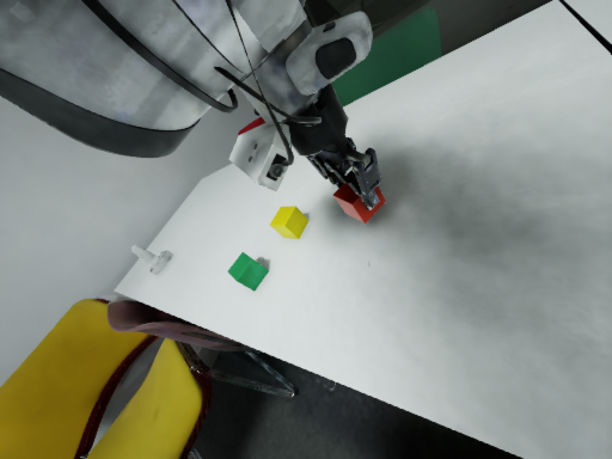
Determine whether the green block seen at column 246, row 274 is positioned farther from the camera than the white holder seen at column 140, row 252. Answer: No
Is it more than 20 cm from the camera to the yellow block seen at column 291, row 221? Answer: Yes
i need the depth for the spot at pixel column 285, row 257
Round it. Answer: 43 cm
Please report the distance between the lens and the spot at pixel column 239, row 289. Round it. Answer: 45 cm
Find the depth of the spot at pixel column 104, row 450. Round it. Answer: 77 cm
